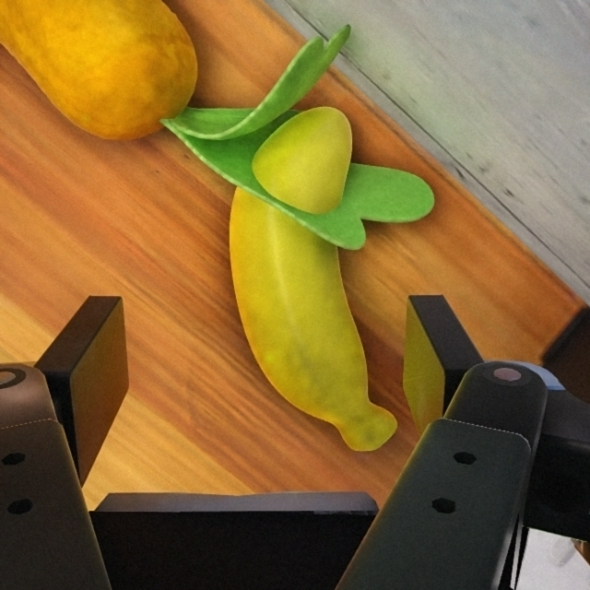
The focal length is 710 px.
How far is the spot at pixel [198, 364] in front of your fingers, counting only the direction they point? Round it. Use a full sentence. The along-axis distance from the fingertips to the spot at pixel [198, 364] works out to 5 centimetres.
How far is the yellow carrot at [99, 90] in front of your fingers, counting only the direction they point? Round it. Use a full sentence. The along-axis distance from the fingertips to the yellow carrot at [99, 90] works out to 3 centimetres.
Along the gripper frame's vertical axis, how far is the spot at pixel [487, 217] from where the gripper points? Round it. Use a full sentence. The gripper's vertical error to the spot at pixel [487, 217], expressed in its own frame, is 1 centimetre up.
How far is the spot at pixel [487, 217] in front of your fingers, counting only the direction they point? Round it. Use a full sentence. The along-axis distance from the fingertips to the spot at pixel [487, 217] works out to 7 centimetres.
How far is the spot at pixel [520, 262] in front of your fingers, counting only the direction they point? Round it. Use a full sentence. The along-axis distance from the fingertips to the spot at pixel [520, 262] works out to 7 centimetres.
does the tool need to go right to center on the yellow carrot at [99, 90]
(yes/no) No
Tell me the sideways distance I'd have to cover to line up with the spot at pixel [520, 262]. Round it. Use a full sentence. Compared with the fingertips, the spot at pixel [520, 262] sits off to the side by 8 centimetres right.
